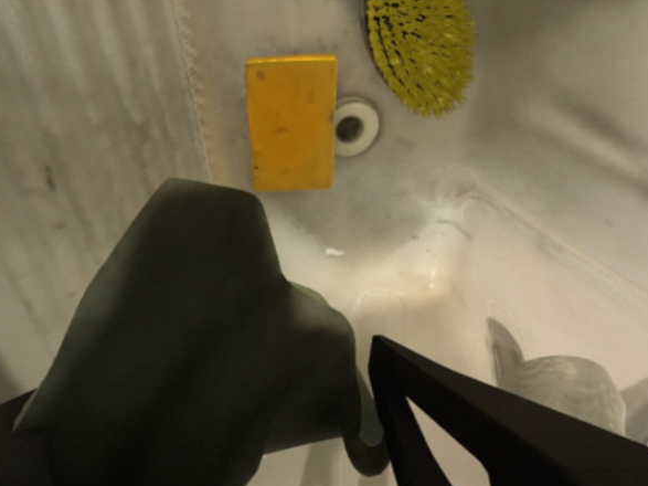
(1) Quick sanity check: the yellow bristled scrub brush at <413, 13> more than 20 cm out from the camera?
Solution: Yes.
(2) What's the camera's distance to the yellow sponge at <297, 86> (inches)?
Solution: About 13.4 in.
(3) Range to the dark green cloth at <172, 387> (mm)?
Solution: About 82 mm.
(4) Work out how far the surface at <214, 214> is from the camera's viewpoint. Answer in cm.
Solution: About 8.7 cm.
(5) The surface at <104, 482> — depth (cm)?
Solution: About 7.2 cm.
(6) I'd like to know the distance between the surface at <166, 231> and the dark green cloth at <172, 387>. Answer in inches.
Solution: About 1.3 in.
